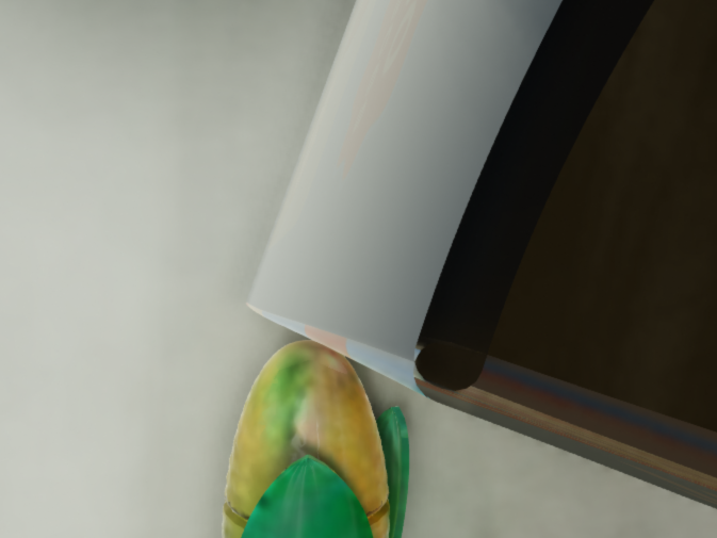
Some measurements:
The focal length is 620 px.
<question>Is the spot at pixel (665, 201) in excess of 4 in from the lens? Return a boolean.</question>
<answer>true</answer>
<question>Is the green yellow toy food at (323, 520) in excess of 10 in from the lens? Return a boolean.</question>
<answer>false</answer>
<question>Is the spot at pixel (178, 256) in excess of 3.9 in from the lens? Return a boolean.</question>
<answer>true</answer>
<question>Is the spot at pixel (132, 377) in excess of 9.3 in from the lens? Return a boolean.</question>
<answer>false</answer>
